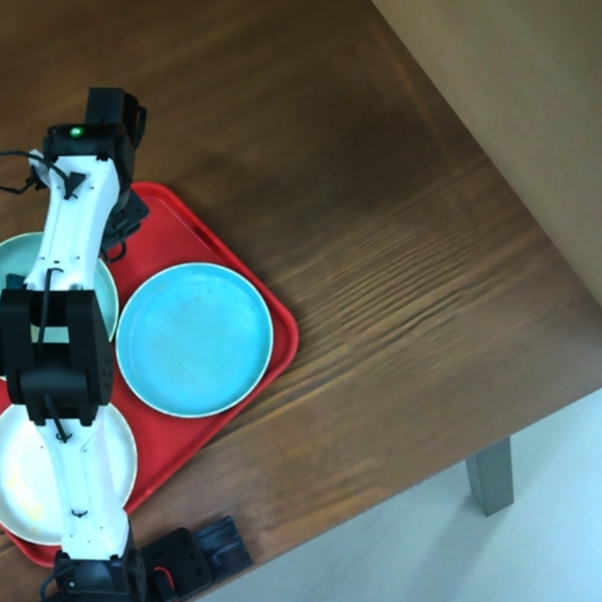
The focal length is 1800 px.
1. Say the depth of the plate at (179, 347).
2.09 metres.
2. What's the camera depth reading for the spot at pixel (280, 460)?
2.05 metres.
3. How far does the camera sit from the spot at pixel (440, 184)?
2.11 metres.
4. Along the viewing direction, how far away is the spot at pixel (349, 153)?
2.14 metres.
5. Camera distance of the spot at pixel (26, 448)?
2.08 metres.
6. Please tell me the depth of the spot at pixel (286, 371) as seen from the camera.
2.08 metres.
